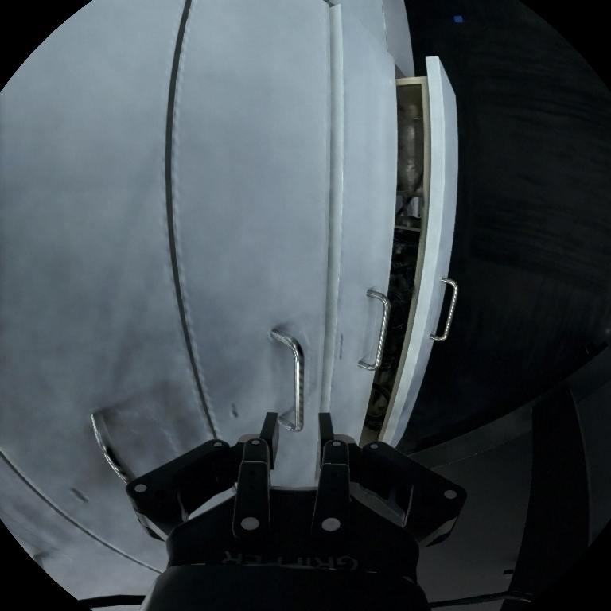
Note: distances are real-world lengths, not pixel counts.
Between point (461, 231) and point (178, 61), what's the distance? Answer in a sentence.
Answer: Between point (461, 231) and point (178, 61), the distance is 22.0 inches.
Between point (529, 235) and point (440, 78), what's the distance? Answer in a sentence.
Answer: Between point (529, 235) and point (440, 78), the distance is 14.0 inches.
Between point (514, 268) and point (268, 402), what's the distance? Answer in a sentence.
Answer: Between point (514, 268) and point (268, 402), the distance is 21.0 inches.
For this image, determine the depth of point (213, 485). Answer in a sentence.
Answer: Seen from the camera, point (213, 485) lies at a depth of 4.0 inches.
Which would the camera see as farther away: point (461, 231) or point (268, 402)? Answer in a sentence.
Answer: Looking at point (461, 231) and point (268, 402), the one further back is point (461, 231).
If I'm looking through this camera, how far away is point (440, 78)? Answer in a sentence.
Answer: From the viewpoint of this photo, point (440, 78) is 8.0 inches away.
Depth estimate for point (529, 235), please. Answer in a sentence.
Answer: Point (529, 235) lies at roughly 14.4 inches from the camera.
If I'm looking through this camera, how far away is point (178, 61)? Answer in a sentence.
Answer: The distance between the lens and point (178, 61) is 3.2 inches.
